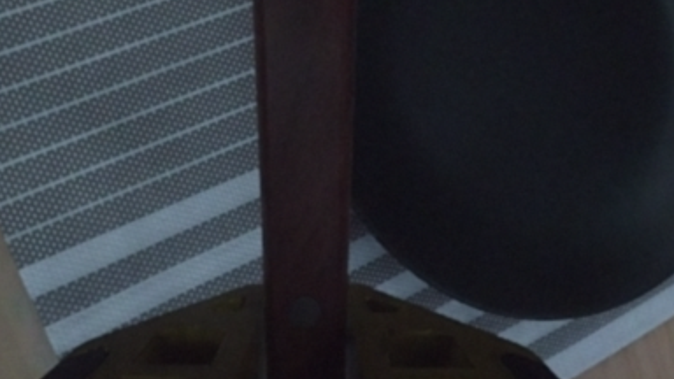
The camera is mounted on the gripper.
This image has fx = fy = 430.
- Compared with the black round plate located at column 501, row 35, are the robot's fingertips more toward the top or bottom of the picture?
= bottom
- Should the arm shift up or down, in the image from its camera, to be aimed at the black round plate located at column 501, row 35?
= up
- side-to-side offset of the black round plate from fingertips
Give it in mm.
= right 81
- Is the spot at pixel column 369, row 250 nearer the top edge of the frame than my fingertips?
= yes
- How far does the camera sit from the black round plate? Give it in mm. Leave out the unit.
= 184
